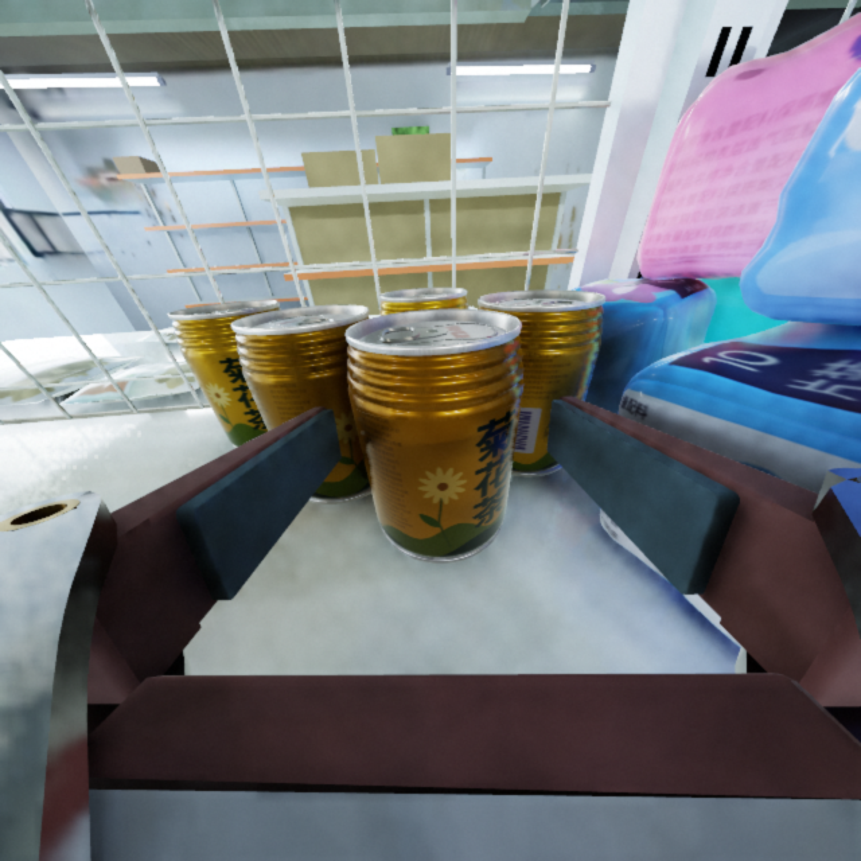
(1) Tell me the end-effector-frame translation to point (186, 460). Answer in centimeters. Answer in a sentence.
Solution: Using the gripper's own axes, the move from the fingertips to point (186, 460) is 17.4 centimeters left, 4.9 centimeters down and 5.9 centimeters forward.
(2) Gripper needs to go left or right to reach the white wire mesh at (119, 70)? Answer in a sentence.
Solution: The white wire mesh at (119, 70) is positioned to the gripper's left.
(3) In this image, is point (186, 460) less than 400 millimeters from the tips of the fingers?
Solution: Yes
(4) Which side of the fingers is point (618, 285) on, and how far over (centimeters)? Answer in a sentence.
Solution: Relative to the jaws, the side-to-side position of point (618, 285) is 10.9 centimeters right.
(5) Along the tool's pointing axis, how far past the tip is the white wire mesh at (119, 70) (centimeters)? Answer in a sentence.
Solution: The gripper's remaining advance to be level with the white wire mesh at (119, 70) is 9.4 centimeters.
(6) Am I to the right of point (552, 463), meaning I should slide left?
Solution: No
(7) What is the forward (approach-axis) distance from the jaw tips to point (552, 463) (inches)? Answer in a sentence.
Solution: The approach depth from the fingertips to point (552, 463) is about 1.2 inches.
